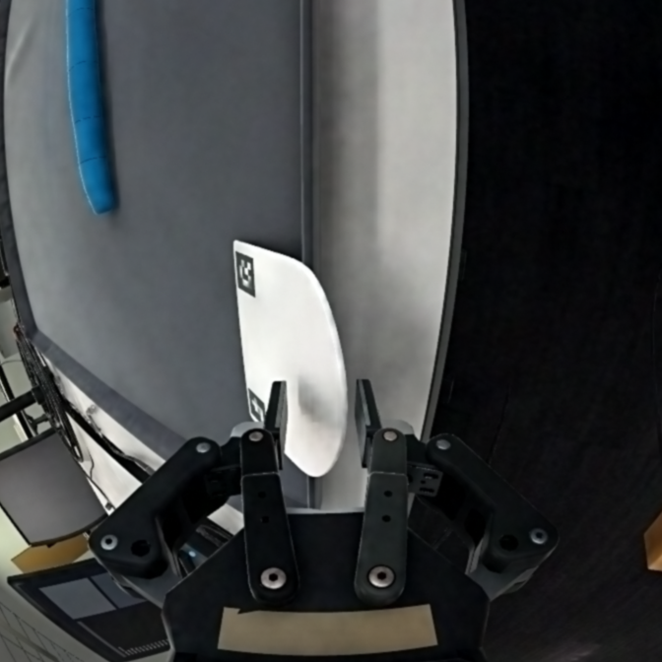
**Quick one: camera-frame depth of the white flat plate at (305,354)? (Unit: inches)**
About 6.2 in

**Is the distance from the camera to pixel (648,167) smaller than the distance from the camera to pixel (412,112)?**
No

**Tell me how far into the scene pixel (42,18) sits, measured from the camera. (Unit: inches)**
About 8.3 in

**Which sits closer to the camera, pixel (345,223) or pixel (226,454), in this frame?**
Pixel (226,454)

